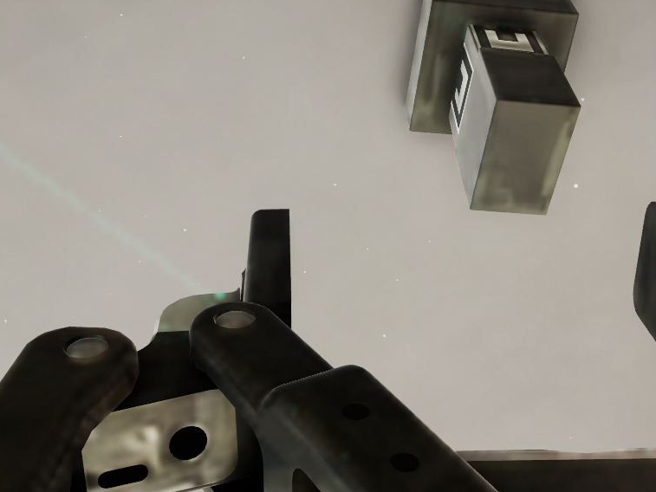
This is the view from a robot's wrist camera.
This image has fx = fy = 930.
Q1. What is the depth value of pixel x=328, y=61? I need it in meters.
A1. 0.280 meters

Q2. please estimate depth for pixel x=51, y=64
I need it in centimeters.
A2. 27.7 centimeters

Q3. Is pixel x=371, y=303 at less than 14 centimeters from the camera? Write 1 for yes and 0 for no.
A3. 0

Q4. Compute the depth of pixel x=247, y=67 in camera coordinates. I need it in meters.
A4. 0.280 meters

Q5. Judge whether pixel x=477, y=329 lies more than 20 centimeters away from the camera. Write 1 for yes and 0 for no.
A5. 1

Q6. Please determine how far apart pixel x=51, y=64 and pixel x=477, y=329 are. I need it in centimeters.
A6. 17.7 centimeters

